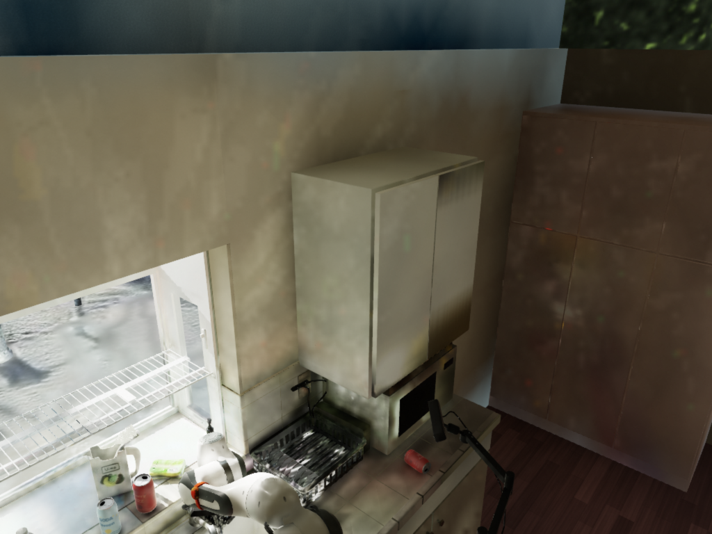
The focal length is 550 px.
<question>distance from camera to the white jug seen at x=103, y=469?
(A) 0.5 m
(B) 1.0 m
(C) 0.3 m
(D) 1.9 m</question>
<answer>(D)</answer>
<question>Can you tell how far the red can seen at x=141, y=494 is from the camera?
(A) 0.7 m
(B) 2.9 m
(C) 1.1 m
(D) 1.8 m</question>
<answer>(D)</answer>
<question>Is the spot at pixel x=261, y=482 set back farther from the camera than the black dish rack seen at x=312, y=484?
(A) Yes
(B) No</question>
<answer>(B)</answer>
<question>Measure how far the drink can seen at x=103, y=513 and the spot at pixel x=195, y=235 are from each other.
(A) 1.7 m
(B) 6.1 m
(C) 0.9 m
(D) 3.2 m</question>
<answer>(C)</answer>
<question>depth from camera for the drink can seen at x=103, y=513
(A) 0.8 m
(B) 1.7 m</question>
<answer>(B)</answer>
